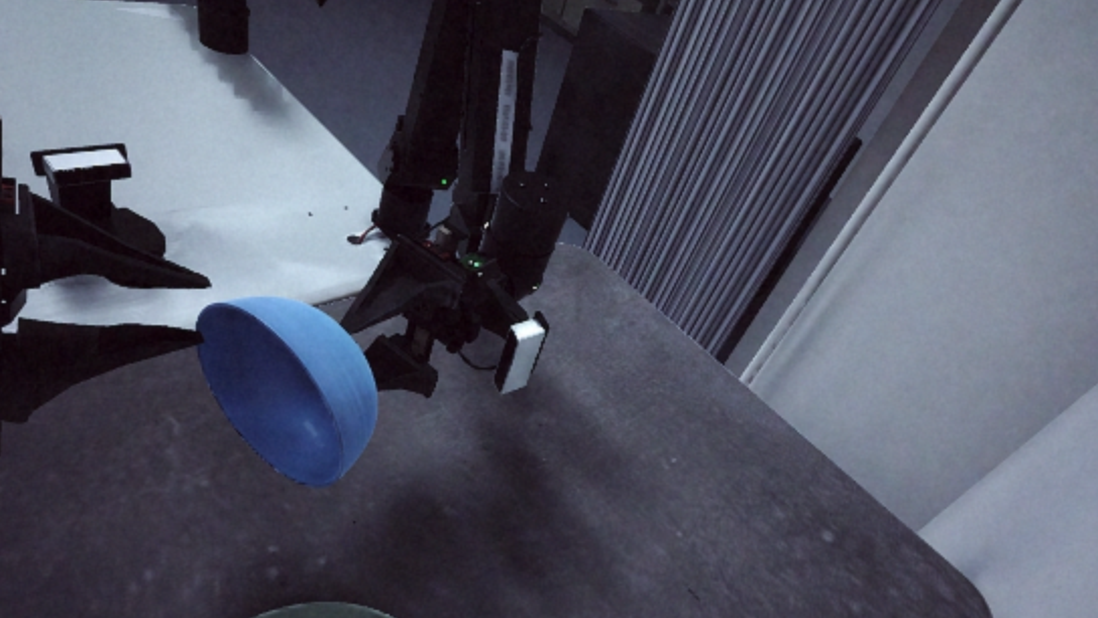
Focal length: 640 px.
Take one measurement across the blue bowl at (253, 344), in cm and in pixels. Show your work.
True size ≈ 12.7 cm
Edge pixels: (211, 303), (361, 452)
Apparent size = sqrt((361 - 211)^2 + (452 - 303)^2) = 211 px
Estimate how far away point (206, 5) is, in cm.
96.2
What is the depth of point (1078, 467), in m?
0.951
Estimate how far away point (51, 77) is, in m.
0.812
